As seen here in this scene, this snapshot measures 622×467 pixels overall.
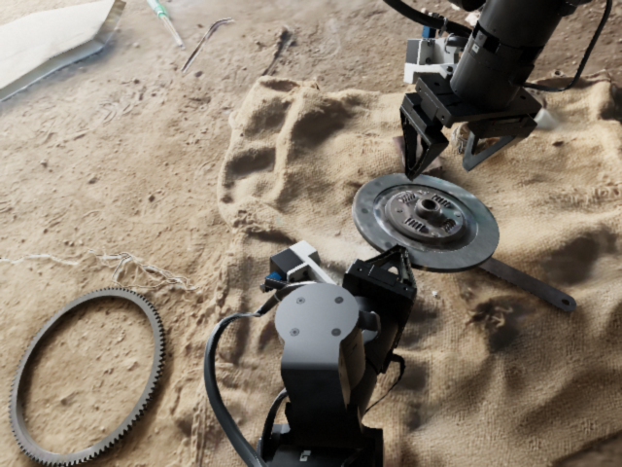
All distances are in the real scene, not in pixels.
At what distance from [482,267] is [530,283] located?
5.8 cm

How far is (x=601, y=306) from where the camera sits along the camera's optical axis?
1.560ft

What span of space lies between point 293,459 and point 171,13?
3.668 feet

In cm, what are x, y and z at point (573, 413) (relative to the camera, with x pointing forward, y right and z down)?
(43.6, 28.9, 19.7)

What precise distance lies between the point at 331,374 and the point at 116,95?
91.0 cm

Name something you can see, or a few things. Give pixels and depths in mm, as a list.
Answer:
- dark toothed flywheel ring (30, 447): 540 mm
- grey clutch disc (449, 243): 459 mm
- dark metal saw blade (548, 294): 484 mm
- screwdriver (153, 5): 1025 mm

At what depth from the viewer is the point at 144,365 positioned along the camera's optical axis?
577 mm

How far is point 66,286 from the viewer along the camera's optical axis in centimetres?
67.8

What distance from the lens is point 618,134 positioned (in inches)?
22.76

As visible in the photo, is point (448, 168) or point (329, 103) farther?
point (329, 103)

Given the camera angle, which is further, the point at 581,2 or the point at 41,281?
the point at 41,281

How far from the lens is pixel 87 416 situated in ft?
1.814

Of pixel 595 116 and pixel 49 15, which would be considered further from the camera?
pixel 49 15

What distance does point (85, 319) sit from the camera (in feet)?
2.088

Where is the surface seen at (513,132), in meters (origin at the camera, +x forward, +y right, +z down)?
(0.375, 0.191, -0.095)

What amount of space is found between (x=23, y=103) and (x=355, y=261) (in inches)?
39.14

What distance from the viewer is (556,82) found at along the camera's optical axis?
66.0 centimetres

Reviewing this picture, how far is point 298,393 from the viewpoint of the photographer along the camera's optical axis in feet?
0.817
